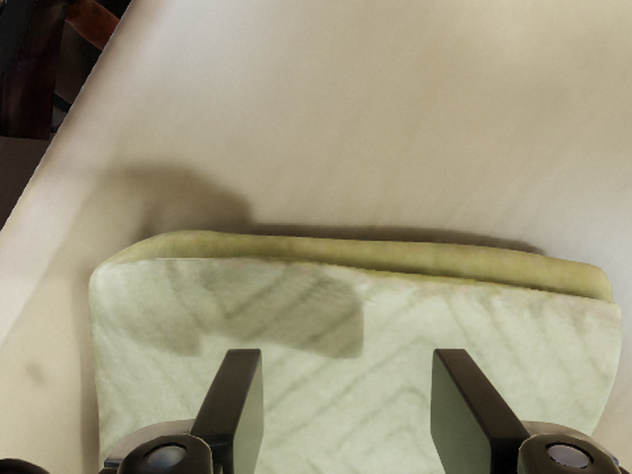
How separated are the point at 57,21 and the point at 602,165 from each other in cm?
29.1

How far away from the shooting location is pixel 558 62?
159 mm

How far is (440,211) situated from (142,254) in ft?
0.337

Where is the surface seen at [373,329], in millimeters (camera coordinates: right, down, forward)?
(16, 27, 133)

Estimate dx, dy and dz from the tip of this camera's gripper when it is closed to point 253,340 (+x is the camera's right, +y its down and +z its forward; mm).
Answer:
(-25, -5, 27)

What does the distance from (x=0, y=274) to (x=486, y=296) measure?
169 mm

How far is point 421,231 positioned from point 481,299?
0.040 metres

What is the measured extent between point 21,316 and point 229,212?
0.087 meters

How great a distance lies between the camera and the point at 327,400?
136 millimetres

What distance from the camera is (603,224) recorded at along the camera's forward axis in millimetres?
166

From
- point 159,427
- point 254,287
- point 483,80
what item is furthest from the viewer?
point 483,80

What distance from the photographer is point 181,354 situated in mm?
136

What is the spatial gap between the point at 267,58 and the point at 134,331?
0.099 metres

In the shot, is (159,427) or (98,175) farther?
(98,175)

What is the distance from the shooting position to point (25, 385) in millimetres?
176

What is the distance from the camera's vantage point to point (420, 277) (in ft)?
0.444

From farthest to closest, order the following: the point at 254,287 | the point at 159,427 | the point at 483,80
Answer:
the point at 483,80 > the point at 254,287 > the point at 159,427

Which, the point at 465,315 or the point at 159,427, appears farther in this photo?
the point at 465,315

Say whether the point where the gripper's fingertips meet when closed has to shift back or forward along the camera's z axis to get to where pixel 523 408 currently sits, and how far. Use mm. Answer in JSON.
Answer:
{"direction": "forward", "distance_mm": 32}

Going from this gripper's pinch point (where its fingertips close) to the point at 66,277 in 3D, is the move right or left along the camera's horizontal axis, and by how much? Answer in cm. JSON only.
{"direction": "left", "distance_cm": 9.8}

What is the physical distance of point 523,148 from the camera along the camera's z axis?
6.42 inches

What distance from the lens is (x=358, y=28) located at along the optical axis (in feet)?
0.519

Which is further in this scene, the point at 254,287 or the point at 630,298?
the point at 630,298

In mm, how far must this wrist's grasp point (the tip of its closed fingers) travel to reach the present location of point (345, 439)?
40

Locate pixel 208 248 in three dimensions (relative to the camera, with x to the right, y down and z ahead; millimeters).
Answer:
(-35, 4, 152)

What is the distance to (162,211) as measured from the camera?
0.548 feet

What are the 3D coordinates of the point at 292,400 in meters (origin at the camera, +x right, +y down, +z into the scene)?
(-0.007, 0.048, 0.136)
